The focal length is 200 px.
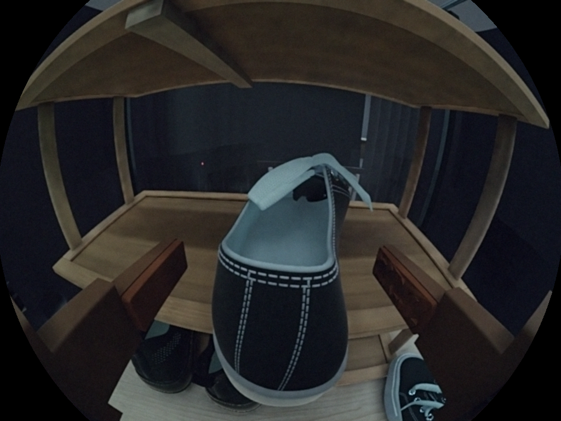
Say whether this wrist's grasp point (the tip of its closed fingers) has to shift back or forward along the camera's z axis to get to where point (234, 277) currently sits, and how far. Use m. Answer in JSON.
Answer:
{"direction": "back", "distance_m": 0.019}

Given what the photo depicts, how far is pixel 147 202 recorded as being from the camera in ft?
0.88

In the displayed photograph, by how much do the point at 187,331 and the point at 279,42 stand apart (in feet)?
1.01

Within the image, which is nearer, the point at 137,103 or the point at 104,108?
the point at 104,108

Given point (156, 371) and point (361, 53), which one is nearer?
point (361, 53)

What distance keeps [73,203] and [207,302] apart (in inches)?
64.43

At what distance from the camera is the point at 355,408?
153mm

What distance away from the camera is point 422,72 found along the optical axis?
8.9cm

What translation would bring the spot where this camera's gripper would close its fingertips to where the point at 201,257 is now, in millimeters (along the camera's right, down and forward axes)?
(-75, 26, 102)

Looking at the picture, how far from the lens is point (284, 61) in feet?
0.44

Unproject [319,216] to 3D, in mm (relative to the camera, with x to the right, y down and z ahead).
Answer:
(38, 6, 188)

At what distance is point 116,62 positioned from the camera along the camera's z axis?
75 millimetres

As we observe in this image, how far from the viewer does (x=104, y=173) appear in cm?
117.2

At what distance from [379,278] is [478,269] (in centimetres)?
168.8

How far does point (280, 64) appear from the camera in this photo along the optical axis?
0.481ft

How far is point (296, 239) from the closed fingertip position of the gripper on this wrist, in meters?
0.08

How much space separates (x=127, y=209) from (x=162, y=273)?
27.3 cm

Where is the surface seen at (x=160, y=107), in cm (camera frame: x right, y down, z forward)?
(-97.5, -83.7, 123.3)

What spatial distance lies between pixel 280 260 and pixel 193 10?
14.7cm

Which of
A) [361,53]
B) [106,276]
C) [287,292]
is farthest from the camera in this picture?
[106,276]

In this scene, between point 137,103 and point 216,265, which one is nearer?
point 216,265

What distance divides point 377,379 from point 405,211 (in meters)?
0.26

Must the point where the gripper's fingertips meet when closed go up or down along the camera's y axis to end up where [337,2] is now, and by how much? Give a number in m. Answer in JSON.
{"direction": "up", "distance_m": 0.098}

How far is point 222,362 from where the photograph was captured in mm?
65

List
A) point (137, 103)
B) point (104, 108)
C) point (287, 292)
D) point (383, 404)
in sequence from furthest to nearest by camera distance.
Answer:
point (137, 103), point (104, 108), point (383, 404), point (287, 292)

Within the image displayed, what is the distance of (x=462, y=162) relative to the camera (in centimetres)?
108.6

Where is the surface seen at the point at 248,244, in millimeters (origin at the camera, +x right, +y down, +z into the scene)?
(-23, 25, 138)
